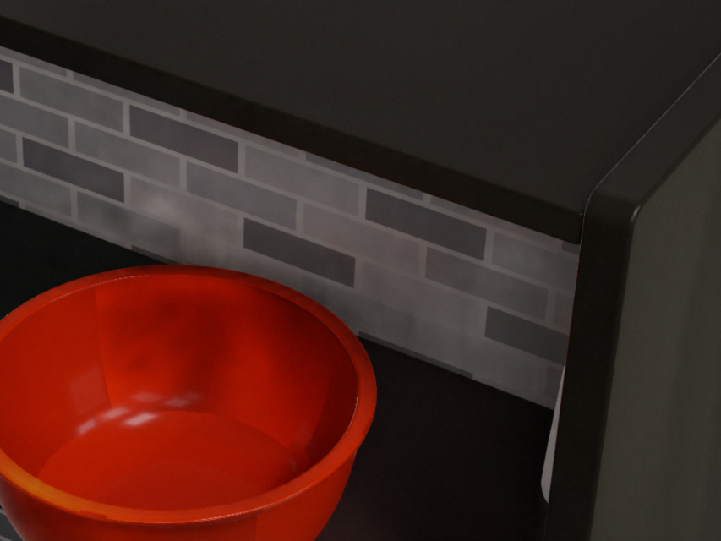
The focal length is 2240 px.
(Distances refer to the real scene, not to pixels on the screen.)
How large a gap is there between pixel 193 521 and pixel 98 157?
215mm

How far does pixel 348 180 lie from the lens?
711 mm

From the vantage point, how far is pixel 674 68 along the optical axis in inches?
22.57

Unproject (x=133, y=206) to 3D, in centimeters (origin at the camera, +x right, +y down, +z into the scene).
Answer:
(-7.7, -2.2, 76.6)

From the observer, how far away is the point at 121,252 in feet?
2.543

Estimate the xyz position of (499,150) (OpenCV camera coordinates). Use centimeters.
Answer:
(3.3, -2.9, 53.6)

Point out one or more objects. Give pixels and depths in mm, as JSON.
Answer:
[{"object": "red bowl", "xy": [222, 398], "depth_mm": 683}]

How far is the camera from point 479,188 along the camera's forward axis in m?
0.526

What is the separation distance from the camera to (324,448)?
0.659 m

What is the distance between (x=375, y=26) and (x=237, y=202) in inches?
6.62

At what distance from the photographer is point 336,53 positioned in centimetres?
57.1

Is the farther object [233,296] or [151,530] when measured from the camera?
[233,296]

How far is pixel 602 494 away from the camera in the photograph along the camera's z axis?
56.1 cm

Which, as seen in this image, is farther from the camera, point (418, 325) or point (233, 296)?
point (418, 325)

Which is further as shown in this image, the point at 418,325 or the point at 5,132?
the point at 5,132

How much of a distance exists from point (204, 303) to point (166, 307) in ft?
0.038

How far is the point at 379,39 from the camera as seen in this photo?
57.8cm

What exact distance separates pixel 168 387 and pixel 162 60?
0.149 meters
